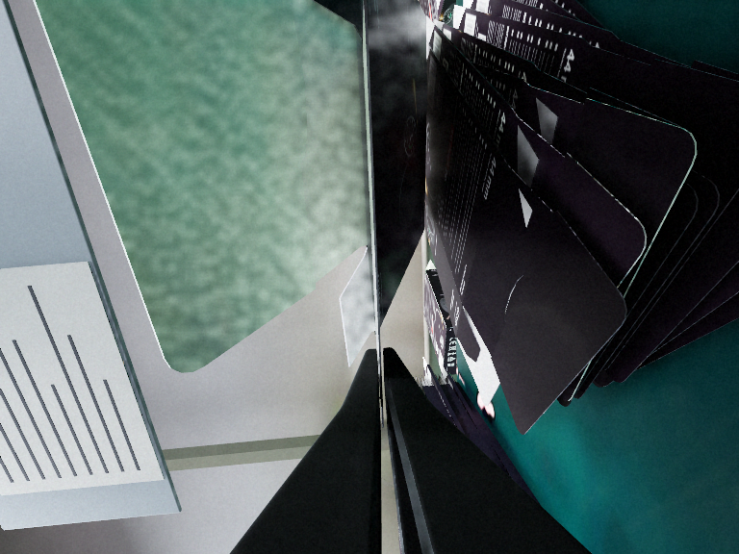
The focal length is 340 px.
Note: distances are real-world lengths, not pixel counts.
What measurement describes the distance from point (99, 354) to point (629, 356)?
18.96 inches

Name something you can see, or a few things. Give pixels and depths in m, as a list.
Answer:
- flattened cardboard boxes (530, 280): 0.135 m

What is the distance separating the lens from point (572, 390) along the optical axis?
0.12m

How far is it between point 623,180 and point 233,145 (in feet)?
0.32

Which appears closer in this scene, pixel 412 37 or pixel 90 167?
pixel 412 37

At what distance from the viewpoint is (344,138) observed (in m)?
0.10

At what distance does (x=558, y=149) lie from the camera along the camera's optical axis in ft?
0.39

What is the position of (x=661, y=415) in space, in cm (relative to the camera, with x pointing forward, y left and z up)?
(12.3, -10.5, -5.0)

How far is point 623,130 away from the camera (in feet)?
0.30

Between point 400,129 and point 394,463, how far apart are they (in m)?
0.14

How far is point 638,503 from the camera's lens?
13.8cm

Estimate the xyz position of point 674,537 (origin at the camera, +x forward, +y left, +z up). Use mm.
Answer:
(123, -109, -93)

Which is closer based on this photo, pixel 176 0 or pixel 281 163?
pixel 176 0

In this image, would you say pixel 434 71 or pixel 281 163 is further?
pixel 434 71

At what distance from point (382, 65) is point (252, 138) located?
77 mm

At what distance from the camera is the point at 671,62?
0.10 meters

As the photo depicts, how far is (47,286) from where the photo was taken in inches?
14.15

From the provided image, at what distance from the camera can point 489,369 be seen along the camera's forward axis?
0.633 ft
